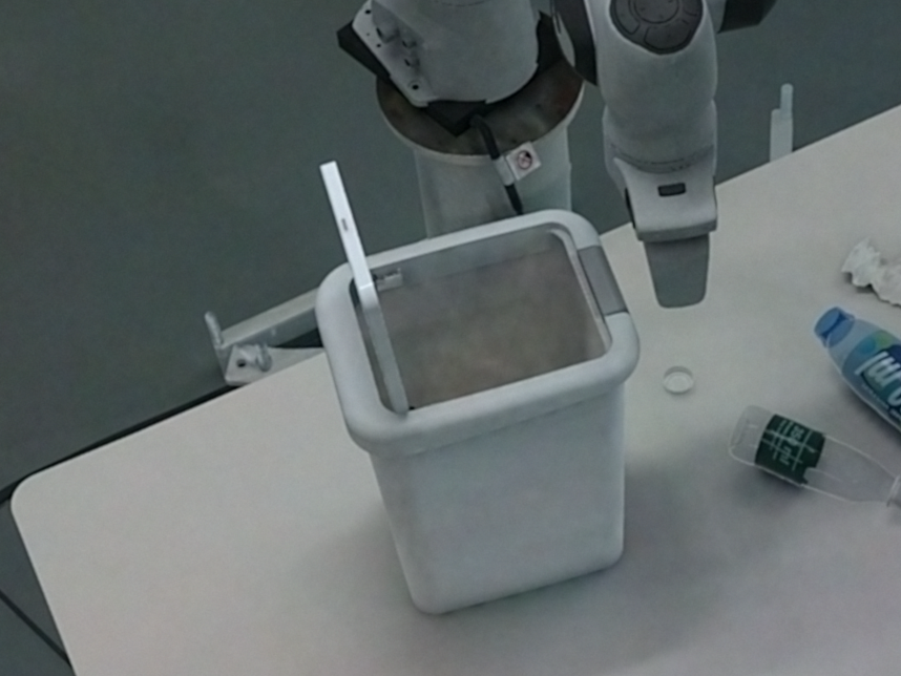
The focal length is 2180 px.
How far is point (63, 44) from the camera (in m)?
3.637
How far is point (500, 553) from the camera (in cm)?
200.6
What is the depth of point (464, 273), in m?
1.937
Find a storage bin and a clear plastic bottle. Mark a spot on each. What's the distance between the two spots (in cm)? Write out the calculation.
Storage bin: at (469, 326), depth ≈ 199.8 cm
Clear plastic bottle: at (820, 470), depth ≈ 206.5 cm
Gap in the image plane ≈ 36.2 cm
Depth gap = 206.5 - 199.8 = 6.7 cm
Straight-line distance = √(gap in the image plane² + depth gap²) = √(36.2² + 6.7²) = 36.8 cm
